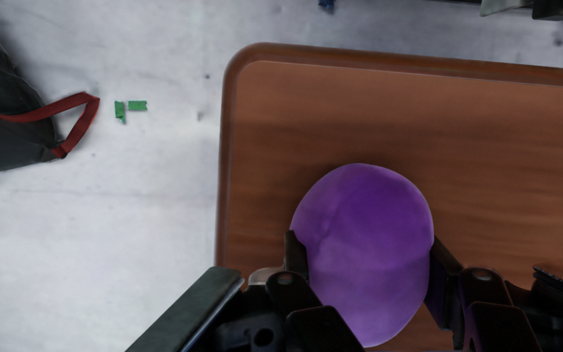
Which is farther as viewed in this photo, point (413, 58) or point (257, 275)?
point (413, 58)

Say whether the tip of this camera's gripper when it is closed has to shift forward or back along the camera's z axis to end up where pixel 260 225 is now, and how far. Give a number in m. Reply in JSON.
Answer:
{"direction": "forward", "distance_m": 0.025}

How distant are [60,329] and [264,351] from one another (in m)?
1.170

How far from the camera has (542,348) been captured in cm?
11.7

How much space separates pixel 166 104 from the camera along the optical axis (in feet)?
3.070

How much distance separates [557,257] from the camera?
0.201 m

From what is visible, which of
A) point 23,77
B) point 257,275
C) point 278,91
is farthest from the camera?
point 23,77

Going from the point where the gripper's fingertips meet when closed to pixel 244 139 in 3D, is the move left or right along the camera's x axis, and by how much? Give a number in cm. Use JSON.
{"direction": "left", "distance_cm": 4.6}

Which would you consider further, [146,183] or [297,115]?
[146,183]

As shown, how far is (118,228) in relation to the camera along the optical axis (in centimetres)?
101.5

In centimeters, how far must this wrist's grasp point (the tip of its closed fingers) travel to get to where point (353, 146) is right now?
4.5

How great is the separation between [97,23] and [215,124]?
31.8 centimetres

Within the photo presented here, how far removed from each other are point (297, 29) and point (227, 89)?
76.2 cm

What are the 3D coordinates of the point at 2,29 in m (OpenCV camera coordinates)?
(-0.582, -0.307, 0.893)

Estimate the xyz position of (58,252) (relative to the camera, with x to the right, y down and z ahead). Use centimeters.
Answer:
(-53.8, 18.4, 103.2)

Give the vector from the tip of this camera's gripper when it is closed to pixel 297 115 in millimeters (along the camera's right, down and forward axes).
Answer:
(-23, -55, 11)

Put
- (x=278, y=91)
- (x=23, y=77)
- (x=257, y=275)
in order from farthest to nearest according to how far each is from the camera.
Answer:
(x=23, y=77)
(x=278, y=91)
(x=257, y=275)

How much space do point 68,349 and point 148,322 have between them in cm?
22.7

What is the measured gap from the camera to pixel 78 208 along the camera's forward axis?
1.001 meters

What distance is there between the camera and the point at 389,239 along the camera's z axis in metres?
0.139

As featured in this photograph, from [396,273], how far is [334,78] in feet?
0.274

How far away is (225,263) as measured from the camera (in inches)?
7.94

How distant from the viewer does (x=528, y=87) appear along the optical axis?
17.9 cm

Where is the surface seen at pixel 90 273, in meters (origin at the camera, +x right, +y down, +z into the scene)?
(-0.467, 0.237, 1.047)

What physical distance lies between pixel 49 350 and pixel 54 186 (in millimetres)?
451

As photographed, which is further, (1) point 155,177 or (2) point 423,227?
(1) point 155,177

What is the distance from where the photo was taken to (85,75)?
3.014ft
